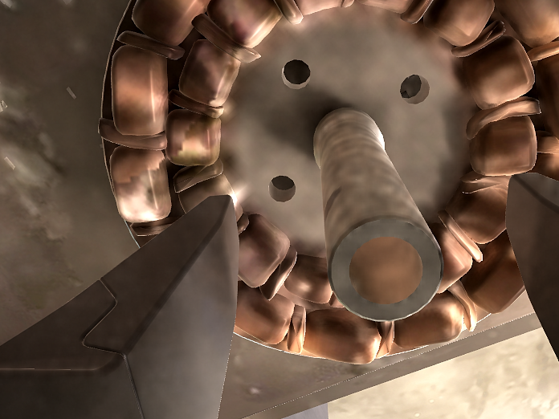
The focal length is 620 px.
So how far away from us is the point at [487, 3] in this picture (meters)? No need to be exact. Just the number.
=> 0.16
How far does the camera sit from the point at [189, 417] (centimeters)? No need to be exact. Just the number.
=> 8
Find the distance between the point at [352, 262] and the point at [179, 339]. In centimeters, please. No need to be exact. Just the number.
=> 3
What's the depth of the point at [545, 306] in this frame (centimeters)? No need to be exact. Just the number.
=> 9
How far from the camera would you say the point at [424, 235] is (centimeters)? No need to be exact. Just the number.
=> 8
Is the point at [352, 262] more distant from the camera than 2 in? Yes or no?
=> yes
